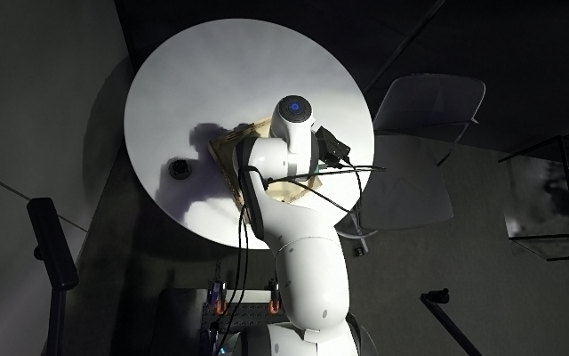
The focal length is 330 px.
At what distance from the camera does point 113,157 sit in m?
2.04

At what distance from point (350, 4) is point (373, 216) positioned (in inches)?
39.59

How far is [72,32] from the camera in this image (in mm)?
1258

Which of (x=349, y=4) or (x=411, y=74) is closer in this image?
(x=411, y=74)

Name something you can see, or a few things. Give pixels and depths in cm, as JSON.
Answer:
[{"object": "chair", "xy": [451, 97], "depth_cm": 141.3}, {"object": "black tapered disc", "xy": [186, 165], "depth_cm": 107.8}]

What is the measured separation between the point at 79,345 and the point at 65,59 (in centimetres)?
144.1

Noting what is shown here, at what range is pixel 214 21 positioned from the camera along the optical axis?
1306 mm

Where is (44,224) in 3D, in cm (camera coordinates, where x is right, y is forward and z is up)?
(-41.9, 58.4, -8.1)

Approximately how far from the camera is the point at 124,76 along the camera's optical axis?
1905 mm

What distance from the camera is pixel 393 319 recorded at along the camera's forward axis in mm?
2220

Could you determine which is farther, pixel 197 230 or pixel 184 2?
pixel 184 2

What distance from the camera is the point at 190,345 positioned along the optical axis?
1069 millimetres

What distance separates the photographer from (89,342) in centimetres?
177.5

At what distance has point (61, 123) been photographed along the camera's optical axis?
1.34 m

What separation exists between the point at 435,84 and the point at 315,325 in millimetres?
1216

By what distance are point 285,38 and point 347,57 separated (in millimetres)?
671

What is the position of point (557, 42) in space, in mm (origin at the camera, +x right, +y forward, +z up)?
(1381, 1692, 685)

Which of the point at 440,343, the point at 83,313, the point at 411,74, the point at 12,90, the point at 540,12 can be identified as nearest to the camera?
the point at 12,90
